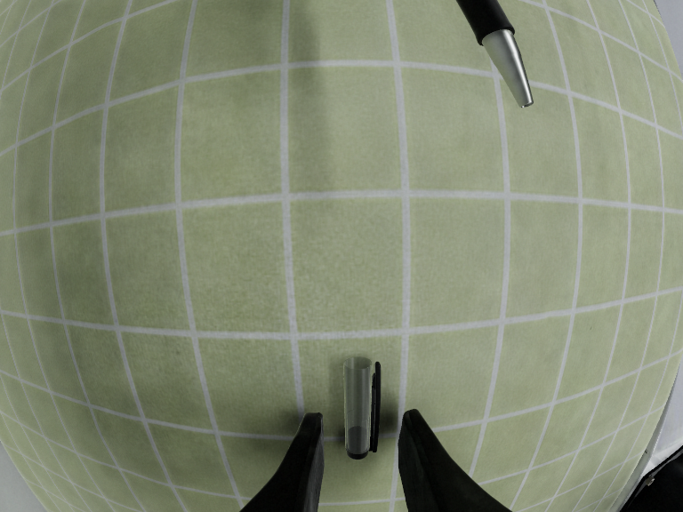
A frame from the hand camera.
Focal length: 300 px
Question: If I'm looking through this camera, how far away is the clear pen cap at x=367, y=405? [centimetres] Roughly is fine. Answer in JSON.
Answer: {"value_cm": 10}

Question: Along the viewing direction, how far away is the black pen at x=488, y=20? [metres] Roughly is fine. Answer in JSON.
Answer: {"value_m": 0.04}

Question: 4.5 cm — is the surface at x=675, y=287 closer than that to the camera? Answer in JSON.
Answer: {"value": false}

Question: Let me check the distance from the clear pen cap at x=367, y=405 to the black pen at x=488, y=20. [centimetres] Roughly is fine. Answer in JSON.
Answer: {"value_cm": 11}

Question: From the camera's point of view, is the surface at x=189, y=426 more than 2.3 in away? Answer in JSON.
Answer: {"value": true}

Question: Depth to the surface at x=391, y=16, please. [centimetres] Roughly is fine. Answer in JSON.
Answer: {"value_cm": 9}

